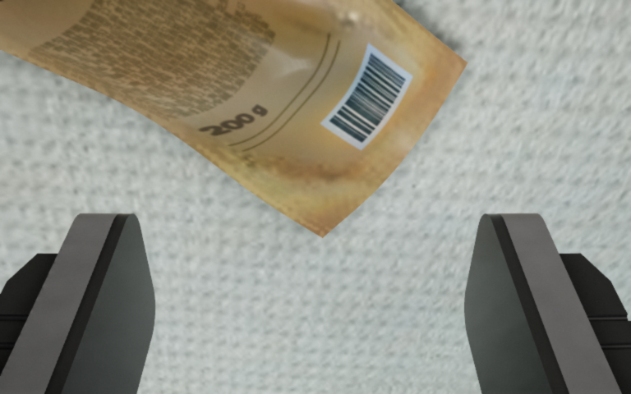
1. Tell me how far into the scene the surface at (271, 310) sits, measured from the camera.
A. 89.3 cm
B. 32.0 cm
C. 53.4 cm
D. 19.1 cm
B. 32.0 cm
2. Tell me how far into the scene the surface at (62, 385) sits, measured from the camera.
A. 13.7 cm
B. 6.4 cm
B. 6.4 cm
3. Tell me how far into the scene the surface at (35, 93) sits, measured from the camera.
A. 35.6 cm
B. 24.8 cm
B. 24.8 cm
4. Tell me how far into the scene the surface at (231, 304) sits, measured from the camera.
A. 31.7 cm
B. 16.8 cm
A. 31.7 cm
